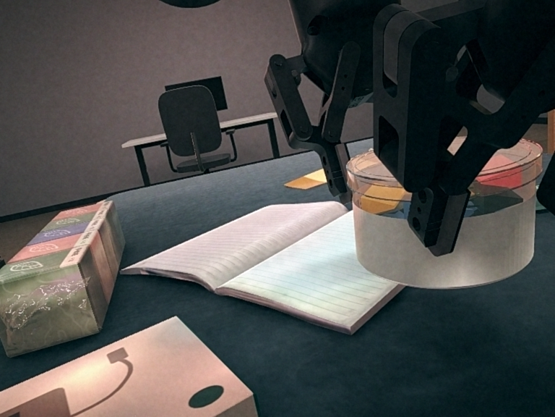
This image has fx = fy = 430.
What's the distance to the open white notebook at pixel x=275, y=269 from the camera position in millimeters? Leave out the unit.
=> 371
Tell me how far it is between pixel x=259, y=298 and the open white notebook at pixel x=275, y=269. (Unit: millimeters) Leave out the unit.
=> 45
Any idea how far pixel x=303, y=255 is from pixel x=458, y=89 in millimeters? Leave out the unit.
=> 246
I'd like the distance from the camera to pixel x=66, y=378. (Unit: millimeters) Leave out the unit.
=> 244
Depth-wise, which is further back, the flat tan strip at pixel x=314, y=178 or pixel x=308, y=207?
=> flat tan strip at pixel x=314, y=178
